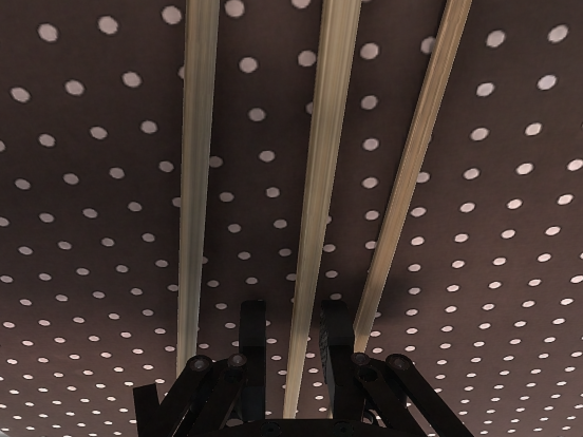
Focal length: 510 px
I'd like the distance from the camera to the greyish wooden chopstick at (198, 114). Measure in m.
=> 0.104
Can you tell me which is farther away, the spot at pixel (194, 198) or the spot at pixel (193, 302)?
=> spot at pixel (193, 302)
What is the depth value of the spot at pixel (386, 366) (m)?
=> 0.142
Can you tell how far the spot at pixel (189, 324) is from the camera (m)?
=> 0.163
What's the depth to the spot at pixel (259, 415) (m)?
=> 0.140
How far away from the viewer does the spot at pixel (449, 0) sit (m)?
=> 0.092
